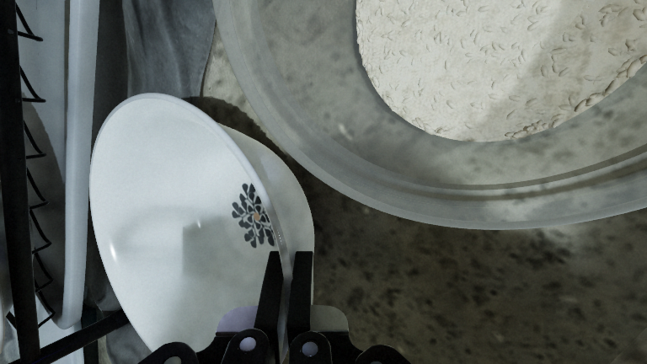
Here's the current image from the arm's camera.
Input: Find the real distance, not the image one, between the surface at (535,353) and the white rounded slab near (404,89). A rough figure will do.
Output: 13 cm.
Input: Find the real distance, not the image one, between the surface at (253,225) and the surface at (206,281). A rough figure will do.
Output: 5 cm.
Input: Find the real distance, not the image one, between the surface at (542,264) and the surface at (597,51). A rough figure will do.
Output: 8 cm.
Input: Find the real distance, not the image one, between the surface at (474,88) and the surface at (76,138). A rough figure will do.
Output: 23 cm.
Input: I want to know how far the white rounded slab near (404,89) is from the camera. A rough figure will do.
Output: 14 cm.
